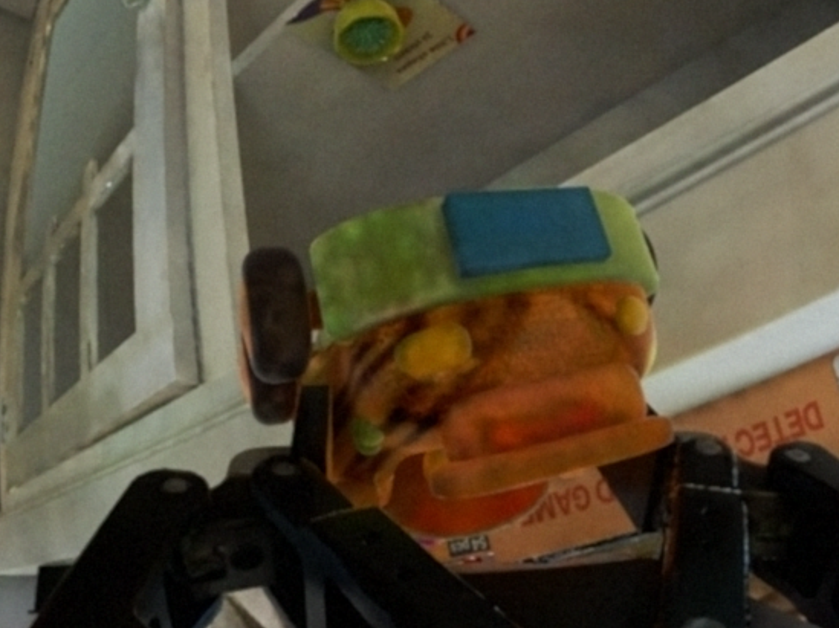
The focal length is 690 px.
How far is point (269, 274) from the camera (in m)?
0.138
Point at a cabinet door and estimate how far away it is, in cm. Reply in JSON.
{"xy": [100, 107], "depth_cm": 75.5}
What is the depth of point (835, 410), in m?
0.285
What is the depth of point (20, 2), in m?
1.141
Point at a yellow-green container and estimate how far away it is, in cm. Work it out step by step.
Pixel: (370, 3)
Opposite edges: (334, 38), (398, 20)
Size in the image = √((398 - 334)² + (38 - 20)²) = 66 px
Physical size ≈ 5.4 cm
Distance = focal length · physical size / size in the image = 690 · 5.4 / 66 = 56.5 cm
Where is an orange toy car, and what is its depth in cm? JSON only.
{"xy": [448, 381], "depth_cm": 11.8}
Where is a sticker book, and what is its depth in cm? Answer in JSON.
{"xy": [422, 35], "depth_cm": 59.8}
